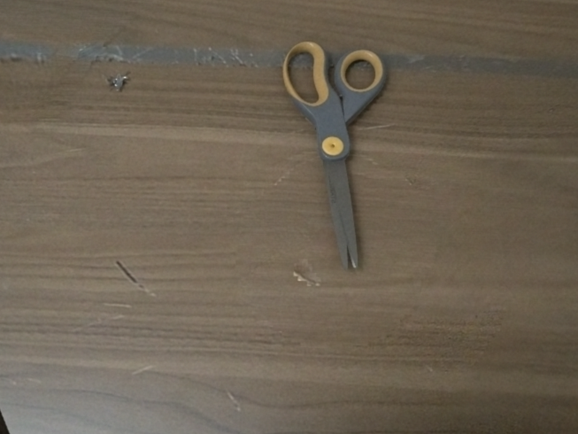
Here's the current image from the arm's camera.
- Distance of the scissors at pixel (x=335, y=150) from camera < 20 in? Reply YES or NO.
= YES
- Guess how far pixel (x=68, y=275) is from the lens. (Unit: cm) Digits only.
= 34.9
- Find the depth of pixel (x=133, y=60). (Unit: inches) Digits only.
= 16.7
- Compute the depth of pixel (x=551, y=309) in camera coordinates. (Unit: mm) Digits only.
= 356
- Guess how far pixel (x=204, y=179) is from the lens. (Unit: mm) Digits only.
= 383
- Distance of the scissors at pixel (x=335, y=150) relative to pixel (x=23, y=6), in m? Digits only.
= 0.319
